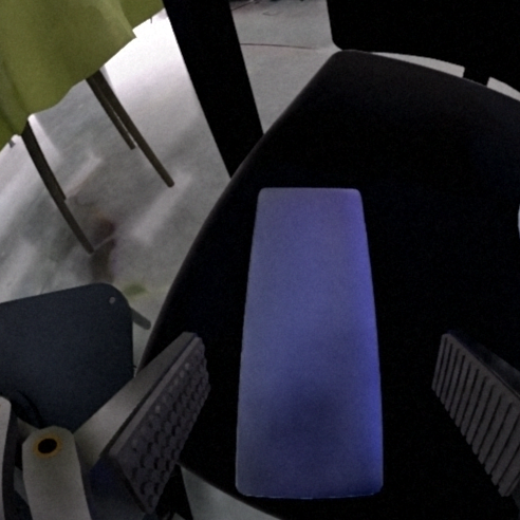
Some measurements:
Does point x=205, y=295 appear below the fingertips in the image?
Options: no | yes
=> no
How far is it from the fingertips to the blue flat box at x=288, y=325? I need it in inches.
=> 0.9 in
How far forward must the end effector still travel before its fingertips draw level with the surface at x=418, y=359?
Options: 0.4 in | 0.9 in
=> 0.9 in
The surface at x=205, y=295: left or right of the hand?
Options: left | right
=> left
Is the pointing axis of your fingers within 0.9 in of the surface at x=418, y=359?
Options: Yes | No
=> No
